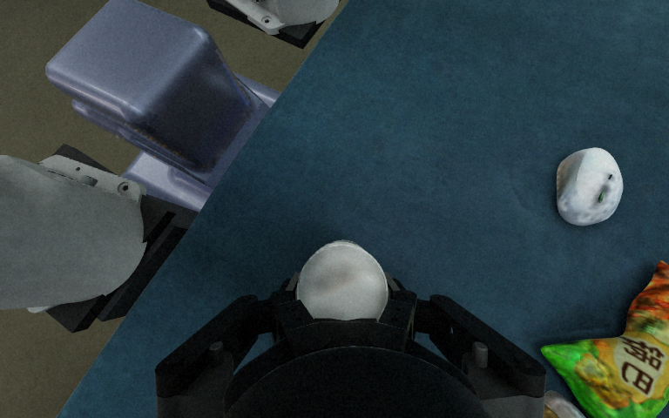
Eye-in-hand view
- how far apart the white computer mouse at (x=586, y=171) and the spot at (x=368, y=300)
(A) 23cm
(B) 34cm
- B
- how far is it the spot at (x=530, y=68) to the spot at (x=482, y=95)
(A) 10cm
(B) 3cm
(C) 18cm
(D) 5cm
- A
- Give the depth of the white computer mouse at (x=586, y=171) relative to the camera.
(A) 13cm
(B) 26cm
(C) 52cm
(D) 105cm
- B
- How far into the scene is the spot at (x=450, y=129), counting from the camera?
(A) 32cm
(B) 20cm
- A
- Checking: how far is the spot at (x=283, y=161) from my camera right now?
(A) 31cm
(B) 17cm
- A
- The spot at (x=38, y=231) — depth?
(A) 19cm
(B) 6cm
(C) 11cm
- A
